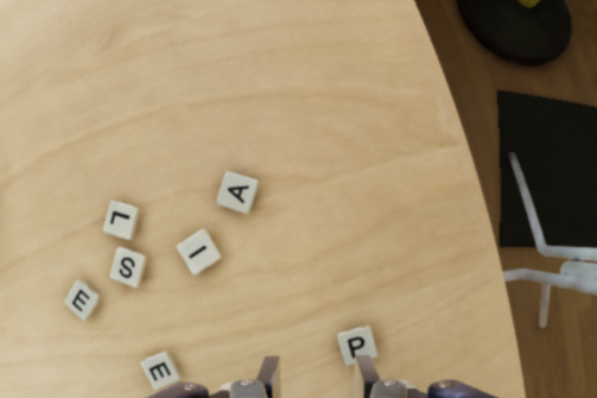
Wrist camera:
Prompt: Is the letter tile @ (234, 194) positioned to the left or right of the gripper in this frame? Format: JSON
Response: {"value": "left"}

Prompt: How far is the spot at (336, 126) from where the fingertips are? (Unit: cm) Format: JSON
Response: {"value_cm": 13.1}

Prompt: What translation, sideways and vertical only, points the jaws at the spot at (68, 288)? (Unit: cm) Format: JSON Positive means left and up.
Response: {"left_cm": 15.0, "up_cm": 3.2}

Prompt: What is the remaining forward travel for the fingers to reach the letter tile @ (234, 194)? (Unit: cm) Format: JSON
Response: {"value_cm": 4.2}

